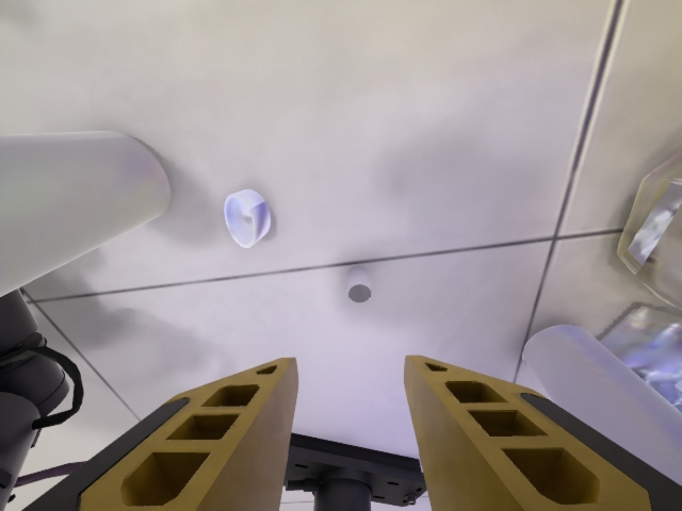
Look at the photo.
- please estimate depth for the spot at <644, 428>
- It's about 0.131 m away.
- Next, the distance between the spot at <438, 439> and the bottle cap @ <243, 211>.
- The distance is about 0.151 m.
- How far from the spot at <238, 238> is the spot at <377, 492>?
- Just about 0.346 m.
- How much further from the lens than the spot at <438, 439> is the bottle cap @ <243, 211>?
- 0.099 m, approximately.
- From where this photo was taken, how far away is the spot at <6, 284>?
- 0.082 m, roughly.
